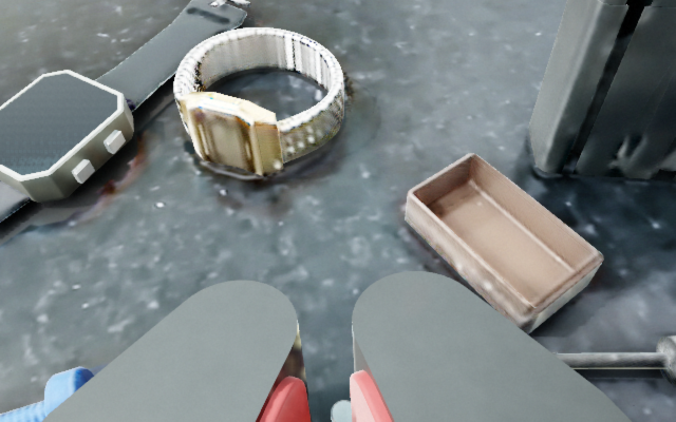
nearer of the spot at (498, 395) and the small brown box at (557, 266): the spot at (498, 395)
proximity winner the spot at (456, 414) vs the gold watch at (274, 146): the spot at (456, 414)
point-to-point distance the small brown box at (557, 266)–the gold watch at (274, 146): 0.094 meters
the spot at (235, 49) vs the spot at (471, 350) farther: the spot at (235, 49)
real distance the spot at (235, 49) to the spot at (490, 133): 0.101 meters
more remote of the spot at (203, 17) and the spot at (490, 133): the spot at (203, 17)
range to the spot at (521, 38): 0.231 meters
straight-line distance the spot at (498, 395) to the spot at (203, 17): 0.203 meters
